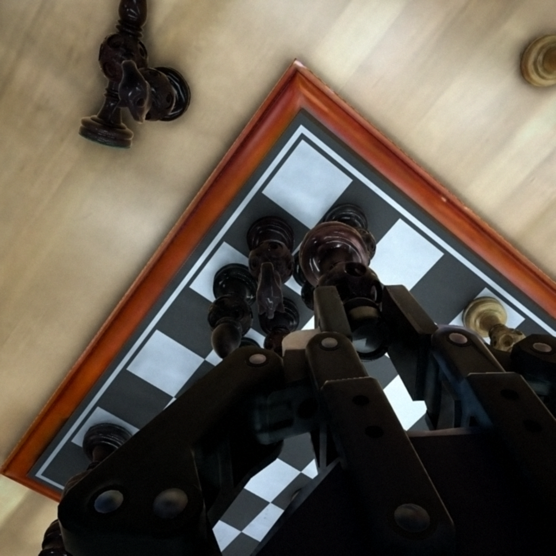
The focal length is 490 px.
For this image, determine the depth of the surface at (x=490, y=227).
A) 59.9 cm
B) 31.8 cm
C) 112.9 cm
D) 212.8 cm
B) 31.8 cm
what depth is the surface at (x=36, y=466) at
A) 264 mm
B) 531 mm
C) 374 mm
C) 374 mm
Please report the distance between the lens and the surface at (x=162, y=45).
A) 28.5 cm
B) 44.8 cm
A) 28.5 cm
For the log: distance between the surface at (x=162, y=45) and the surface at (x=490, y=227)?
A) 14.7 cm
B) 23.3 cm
B) 23.3 cm
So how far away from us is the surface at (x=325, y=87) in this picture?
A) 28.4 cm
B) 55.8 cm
A) 28.4 cm
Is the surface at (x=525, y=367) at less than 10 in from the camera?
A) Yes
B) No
A) Yes
